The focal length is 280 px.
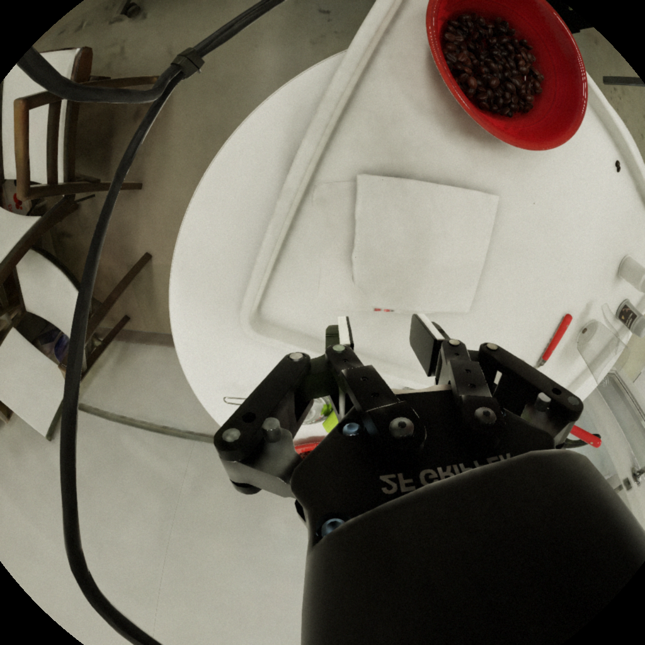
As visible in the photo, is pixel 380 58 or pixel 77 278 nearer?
pixel 380 58

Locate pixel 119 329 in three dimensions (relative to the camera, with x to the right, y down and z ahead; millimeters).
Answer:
(-997, 33, 1108)

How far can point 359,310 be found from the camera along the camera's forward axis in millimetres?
303

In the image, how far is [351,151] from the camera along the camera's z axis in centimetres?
20.4

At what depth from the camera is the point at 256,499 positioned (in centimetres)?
70.9

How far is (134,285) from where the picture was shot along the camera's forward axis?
1.10m

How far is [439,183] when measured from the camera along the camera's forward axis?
0.22 meters

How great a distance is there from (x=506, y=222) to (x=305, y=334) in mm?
260

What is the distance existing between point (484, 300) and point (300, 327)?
22.4cm

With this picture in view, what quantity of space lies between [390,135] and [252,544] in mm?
920

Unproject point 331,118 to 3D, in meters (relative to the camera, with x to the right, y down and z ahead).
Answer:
(0.006, -0.153, 0.169)

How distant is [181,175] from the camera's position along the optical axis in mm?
827

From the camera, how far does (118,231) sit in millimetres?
938

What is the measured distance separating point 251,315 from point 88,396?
3.902 feet

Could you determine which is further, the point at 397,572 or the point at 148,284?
the point at 148,284

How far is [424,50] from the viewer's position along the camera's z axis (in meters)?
0.14

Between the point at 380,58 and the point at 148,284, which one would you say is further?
the point at 148,284
